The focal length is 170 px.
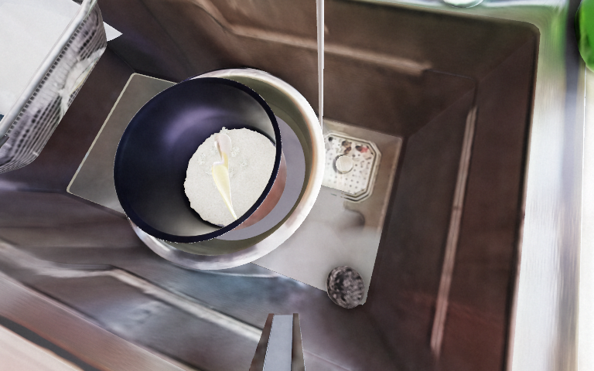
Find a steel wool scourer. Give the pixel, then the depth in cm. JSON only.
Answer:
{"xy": [343, 282], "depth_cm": 28.1}

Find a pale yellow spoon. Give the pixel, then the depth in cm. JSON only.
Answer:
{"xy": [217, 170], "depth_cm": 22.2}

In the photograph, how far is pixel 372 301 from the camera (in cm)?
28.6

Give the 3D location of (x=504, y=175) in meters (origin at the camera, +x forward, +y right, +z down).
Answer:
(0.146, 0.176, -0.008)

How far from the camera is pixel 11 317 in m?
0.135

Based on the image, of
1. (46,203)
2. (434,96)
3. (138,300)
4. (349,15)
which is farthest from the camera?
(46,203)

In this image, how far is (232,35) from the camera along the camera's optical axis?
26.0 cm

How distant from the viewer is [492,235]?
142 mm

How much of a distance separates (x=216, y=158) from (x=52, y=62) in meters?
0.211

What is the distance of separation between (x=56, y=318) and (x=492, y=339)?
324 millimetres

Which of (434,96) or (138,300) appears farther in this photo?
(434,96)

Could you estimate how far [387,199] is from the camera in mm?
328

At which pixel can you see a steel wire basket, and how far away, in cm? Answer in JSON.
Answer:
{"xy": [49, 89], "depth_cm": 20.6}

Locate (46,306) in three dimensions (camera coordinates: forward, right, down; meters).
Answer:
(0.138, -0.200, 0.097)

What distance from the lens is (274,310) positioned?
0.735 ft

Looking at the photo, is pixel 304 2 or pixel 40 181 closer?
pixel 304 2

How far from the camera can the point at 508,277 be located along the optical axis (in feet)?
0.401

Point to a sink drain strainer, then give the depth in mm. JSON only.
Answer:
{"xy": [345, 155], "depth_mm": 354}

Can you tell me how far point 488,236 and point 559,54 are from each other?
0.166 meters

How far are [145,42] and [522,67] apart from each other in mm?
566

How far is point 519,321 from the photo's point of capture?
11.3 cm
